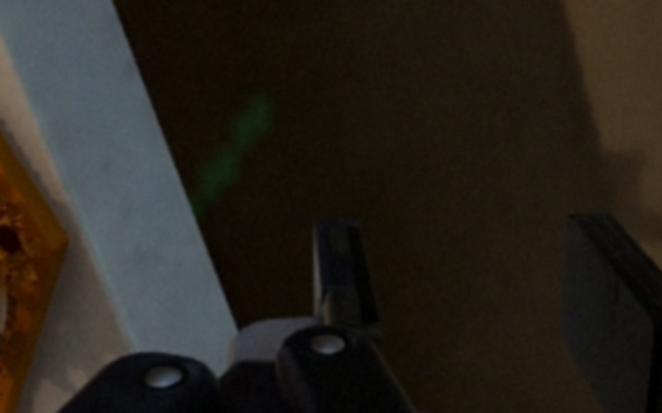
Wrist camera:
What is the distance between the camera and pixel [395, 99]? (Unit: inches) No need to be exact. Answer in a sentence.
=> Along the camera's viewing axis, pixel [395, 99] is 16 inches out.
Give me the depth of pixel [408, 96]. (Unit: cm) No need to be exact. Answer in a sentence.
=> In this image, the depth of pixel [408, 96] is roughly 42 centimeters.
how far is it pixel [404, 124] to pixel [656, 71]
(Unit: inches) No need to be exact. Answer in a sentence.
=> A straight line from pixel [404, 124] to pixel [656, 71] would be 4 inches long.
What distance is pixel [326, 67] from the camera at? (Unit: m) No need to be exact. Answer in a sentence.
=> The distance from the camera to pixel [326, 67] is 0.43 meters.
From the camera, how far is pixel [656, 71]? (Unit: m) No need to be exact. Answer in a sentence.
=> The depth of pixel [656, 71] is 0.36 meters.
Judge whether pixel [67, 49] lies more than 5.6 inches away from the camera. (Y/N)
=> Y
